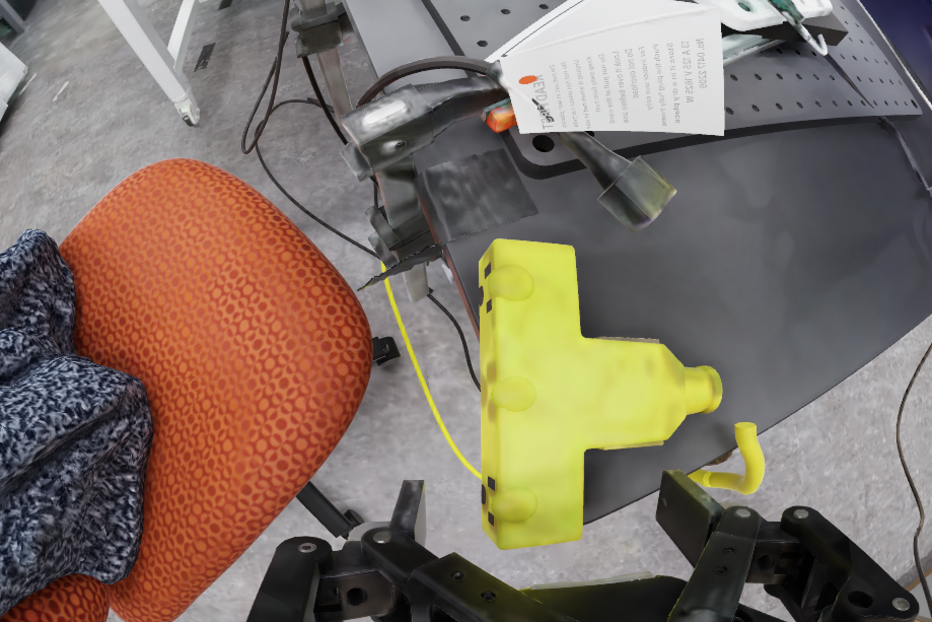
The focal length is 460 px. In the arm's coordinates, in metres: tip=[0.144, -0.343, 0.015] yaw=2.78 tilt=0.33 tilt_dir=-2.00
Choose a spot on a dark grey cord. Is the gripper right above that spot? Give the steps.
Dark grey cord: pixel (442, 62)
Going straight down, the gripper lands at: (536, 485)
Offset right in the picture ≈ -0.038 m
Offset up in the picture ≈ 0.178 m
Picture right, in the arm's axes = (cos(yaw), sin(yaw)) = (cos(2.78), sin(2.78)) = (-0.935, 0.354)
Picture up, in the arm's axes = (-sin(yaw), cos(yaw)) = (-0.354, -0.935)
Move = offset right * picture right + offset up * picture up = -0.038 * (-0.935, 0.354) + 0.178 * (-0.354, -0.935) = (-0.027, -0.180) m
Goal = tip + move = (0.144, -0.343) + (-0.027, -0.180) = (0.117, -0.523) m
Length of the move = sqrt((-0.027)^2 + (-0.180)^2) = 0.182 m
Lined up (within 0.02 m)? 0.182 >= 0.02, so no
